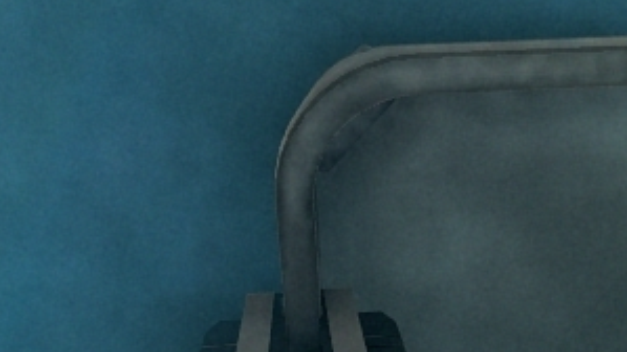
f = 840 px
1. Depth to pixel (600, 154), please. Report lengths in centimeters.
16.9
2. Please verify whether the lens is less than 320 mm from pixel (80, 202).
yes
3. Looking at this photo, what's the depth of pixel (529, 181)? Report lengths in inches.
6.7
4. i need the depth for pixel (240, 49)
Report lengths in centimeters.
16.6
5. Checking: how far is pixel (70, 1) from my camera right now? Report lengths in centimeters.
16.2
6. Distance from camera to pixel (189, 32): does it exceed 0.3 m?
no
